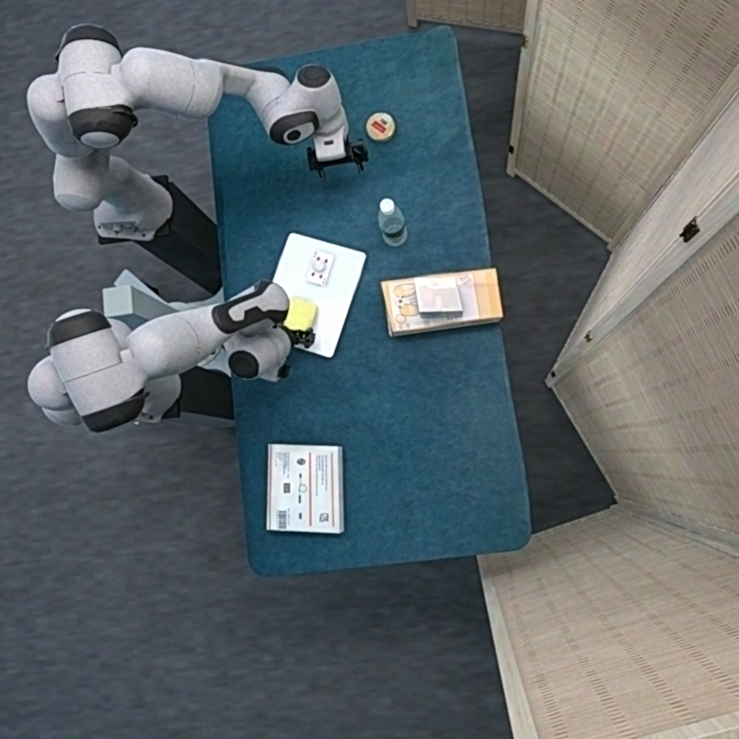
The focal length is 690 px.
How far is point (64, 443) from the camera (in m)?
2.619
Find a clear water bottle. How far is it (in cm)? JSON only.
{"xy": [396, 227], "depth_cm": 167.8}
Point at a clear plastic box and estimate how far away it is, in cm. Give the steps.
Location: (436, 298)
Endpoints: (417, 298), (459, 298)
Apparent size = 459 − 417 = 42 px
Real size ≈ 9.9 cm
Distance from the camera = focal length × real size / apparent size = 690 × 9.9 / 42 = 162.6 cm
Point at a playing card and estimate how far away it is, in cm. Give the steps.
Location: (322, 277)
Endpoints: (314, 282), (324, 252)
Apparent size = √((324 − 314)² + (282 − 252)²) = 32 px
Real size ≈ 8.5 cm
Distance from the camera = focal length × real size / apparent size = 690 × 8.5 / 32 = 183.3 cm
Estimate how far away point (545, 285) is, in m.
2.469
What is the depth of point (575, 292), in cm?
245.2
